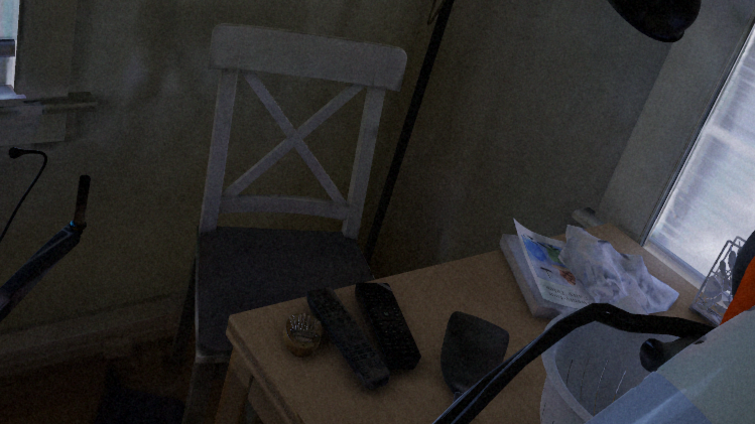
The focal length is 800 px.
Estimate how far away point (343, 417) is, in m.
1.020
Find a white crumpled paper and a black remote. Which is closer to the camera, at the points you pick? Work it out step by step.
White crumpled paper: pixel (597, 259), depth ≈ 142.1 cm
Black remote: pixel (382, 329), depth ≈ 114.8 cm
Comparison: 114.8 < 142.1
Closer to the camera: black remote
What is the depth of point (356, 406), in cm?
104.2
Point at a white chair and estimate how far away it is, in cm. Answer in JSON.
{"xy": [242, 260], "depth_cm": 170.7}
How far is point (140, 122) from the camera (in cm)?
183.2
